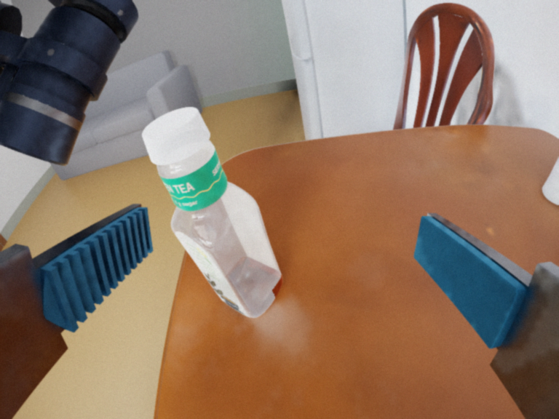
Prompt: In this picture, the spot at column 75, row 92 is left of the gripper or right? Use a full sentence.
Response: Horizontally, the spot at column 75, row 92 is offset from the gripper to the left.

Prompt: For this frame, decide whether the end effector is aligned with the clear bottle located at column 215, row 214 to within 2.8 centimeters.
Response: Nope

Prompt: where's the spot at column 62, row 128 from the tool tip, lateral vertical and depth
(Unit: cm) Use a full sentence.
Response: Using the gripper's own axes, the move from the fingertips to the spot at column 62, row 128 is 15.0 centimeters left, 4.6 centimeters up and 6.3 centimeters forward.

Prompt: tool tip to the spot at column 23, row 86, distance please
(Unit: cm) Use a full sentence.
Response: The separation between the fingertips and the spot at column 23, row 86 measures 18.8 centimeters.

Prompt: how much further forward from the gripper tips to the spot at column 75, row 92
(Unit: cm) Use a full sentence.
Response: Depth-wise, along the approach, the spot at column 75, row 92 lies in front of the fingers by 7.1 centimeters.

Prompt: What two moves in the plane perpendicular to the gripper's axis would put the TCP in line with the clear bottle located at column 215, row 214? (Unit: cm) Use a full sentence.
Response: Aligning the claw with the clear bottle located at column 215, row 214 in the tool frame takes 4.7 centimeters left and 2.3 centimeters down.

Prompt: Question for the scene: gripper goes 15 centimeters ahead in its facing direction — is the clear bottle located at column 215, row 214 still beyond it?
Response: Nope

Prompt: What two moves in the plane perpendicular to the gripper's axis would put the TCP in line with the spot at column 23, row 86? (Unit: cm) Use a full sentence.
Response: To center the spot at column 23, row 86 on the tool axis, the gripper moves 16.7 centimeters left and 7.8 centimeters up.

